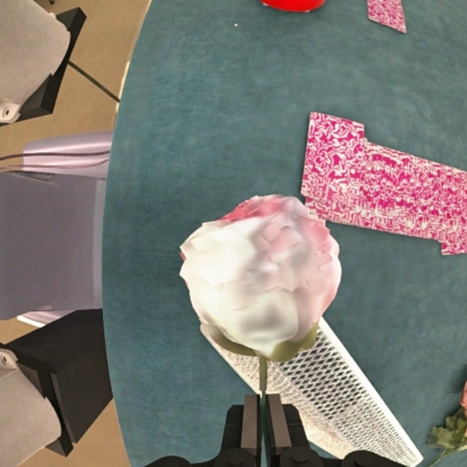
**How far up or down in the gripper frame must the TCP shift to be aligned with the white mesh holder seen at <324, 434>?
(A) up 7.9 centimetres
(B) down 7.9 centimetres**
B

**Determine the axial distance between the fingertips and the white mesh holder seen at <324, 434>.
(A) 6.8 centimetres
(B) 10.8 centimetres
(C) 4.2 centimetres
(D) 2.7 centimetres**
A

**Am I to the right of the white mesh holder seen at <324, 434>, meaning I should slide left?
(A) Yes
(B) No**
B

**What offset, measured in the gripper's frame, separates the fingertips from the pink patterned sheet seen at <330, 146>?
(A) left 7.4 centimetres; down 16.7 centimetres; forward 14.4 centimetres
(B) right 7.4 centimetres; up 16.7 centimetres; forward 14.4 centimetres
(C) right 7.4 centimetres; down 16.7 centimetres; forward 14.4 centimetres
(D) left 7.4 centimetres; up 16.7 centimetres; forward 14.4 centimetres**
B

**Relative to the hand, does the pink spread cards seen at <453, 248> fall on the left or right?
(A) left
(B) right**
B

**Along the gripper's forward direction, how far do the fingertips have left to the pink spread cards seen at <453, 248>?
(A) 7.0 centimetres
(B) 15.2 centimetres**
B

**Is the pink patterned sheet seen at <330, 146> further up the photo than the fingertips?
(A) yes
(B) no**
A

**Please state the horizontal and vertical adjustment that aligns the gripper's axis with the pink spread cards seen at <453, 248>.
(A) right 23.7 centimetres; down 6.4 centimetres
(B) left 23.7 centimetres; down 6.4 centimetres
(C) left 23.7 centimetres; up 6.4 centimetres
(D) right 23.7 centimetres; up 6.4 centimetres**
D

